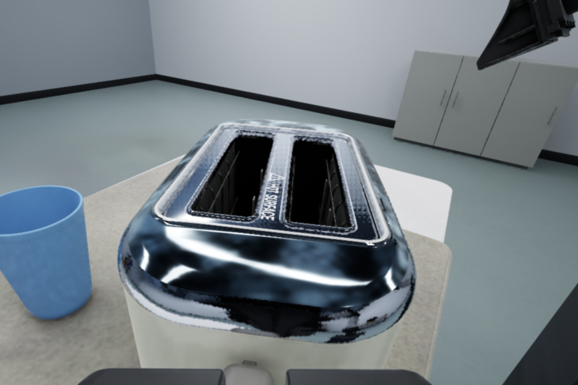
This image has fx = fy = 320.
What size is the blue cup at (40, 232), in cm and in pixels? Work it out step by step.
Real span ≈ 12.4 cm
Endpoints: (11, 191), (87, 299)
Apparent span = √((87 - 11)² + (299 - 191)²) = 132 px
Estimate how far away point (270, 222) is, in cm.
16.9
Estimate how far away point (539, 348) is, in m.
0.508
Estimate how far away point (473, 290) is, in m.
1.507
